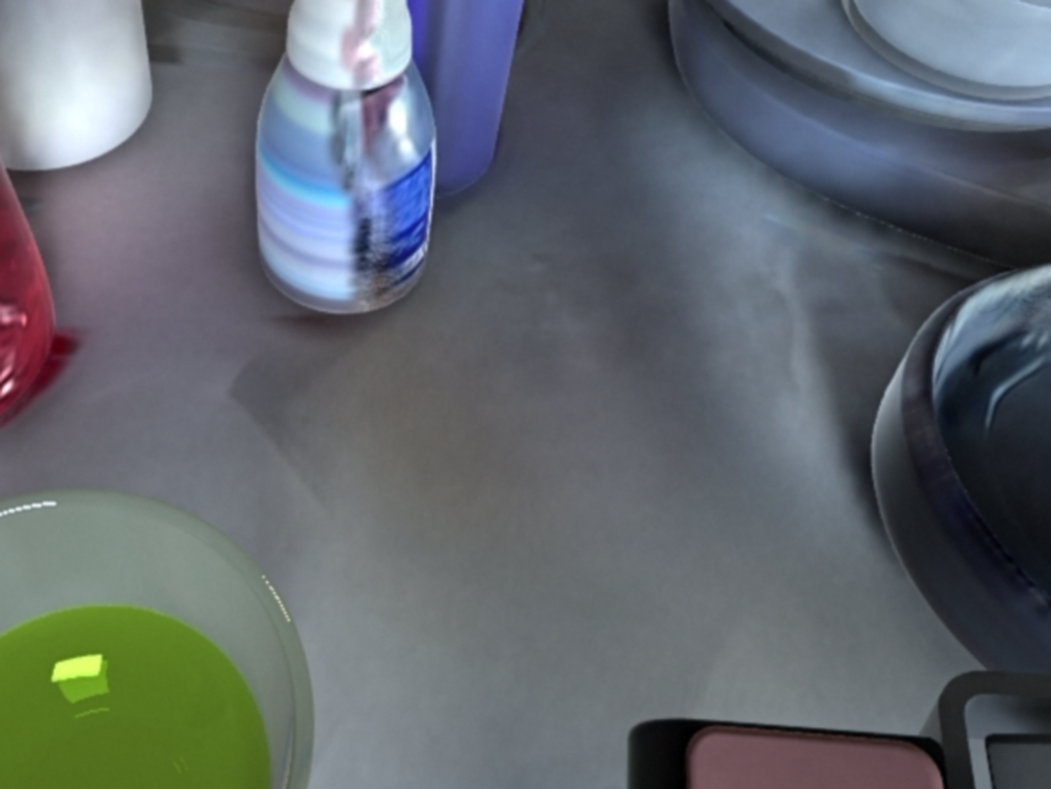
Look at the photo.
Measured from the camera, the small clear bottle seen at column 354, row 238 is 8.3 in away.
Side to side, the width of the small clear bottle seen at column 354, row 238 is about 1.5 in.
